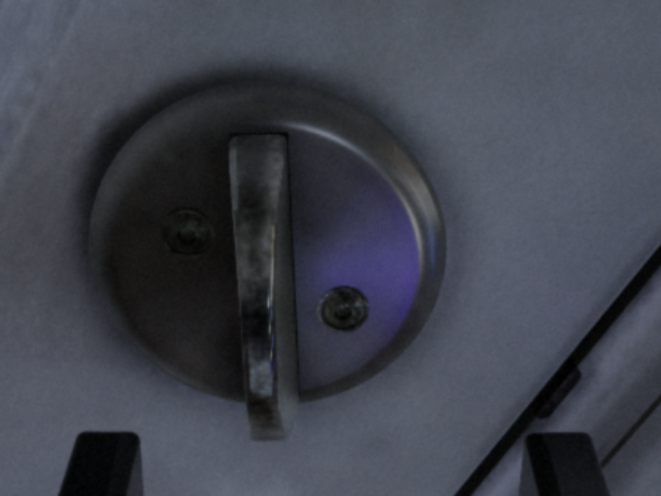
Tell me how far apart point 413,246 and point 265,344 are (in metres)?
0.035

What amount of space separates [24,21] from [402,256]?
7.6 centimetres

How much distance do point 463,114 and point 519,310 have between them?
4.0 cm

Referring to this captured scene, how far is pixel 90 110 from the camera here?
18.7cm

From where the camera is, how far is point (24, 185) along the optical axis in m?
0.193

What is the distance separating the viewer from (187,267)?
18.9cm

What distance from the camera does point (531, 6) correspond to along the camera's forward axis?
179 mm

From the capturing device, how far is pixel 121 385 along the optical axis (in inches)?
8.36

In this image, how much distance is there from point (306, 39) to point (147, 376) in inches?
2.89

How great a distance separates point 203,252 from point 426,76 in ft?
0.157

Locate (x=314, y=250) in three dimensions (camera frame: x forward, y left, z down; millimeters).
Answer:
(187, 3, 1)

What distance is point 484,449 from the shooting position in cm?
21.9

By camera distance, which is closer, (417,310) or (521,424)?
(417,310)

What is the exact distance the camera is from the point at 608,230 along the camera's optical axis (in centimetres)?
19.7

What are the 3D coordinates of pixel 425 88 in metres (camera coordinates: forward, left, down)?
(0.185, -0.016, -0.027)

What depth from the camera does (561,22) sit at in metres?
0.180

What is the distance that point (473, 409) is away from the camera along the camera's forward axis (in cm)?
21.5

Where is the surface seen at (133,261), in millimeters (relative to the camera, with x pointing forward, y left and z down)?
(189, 34, 2)

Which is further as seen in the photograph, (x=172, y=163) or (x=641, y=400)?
(x=641, y=400)

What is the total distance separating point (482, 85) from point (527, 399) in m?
0.065

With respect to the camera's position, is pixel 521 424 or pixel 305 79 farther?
pixel 521 424
